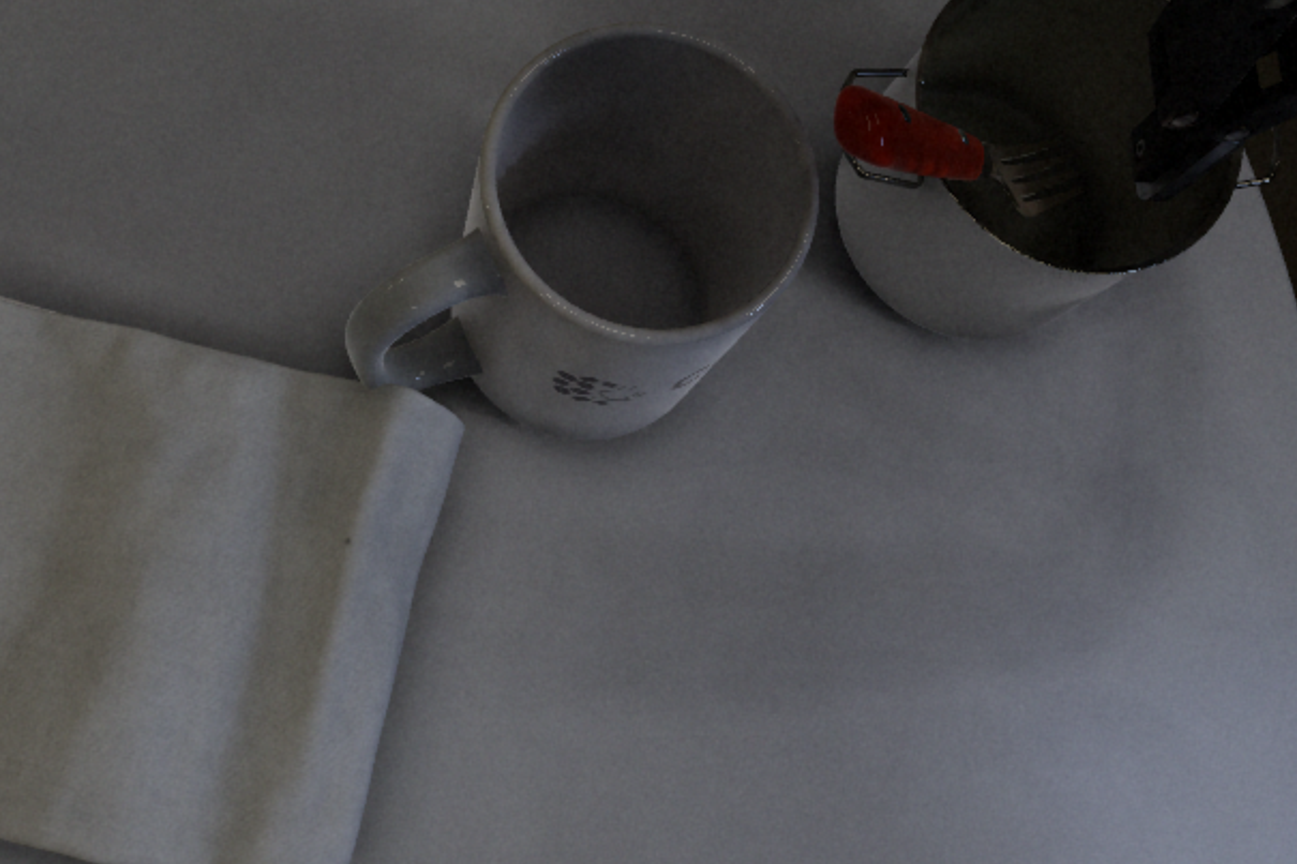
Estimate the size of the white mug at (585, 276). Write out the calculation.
Physical size ≈ 11.7 cm
Edge pixels: (497, 405), (739, 52)
Apparent size = sqrt((739 - 497)^2 + (405 - 52)^2) = 428 px
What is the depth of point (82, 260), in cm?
37.1
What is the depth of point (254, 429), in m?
0.339
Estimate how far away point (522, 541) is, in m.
0.368
